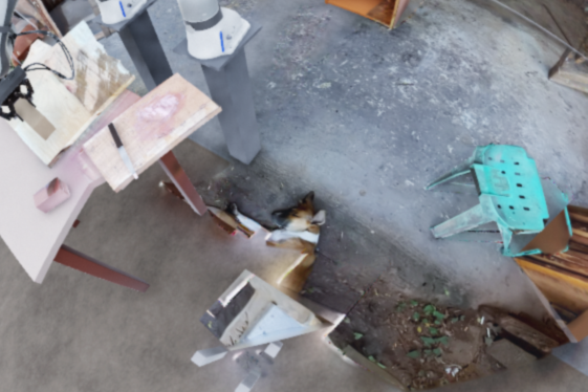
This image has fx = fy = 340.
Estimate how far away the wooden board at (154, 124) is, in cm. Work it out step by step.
Actual size ≈ 26.2 cm
Opposite edges: (124, 148), (199, 90)
Apparent size = √((199 − 124)² + (148 − 90)²) = 95 px
Distance = focal length × actual size ÷ apparent size = 340 × 26.2 ÷ 95 = 93.8 cm
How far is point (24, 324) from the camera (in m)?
1.500
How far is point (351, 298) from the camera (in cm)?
142.6
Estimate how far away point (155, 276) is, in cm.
156.1
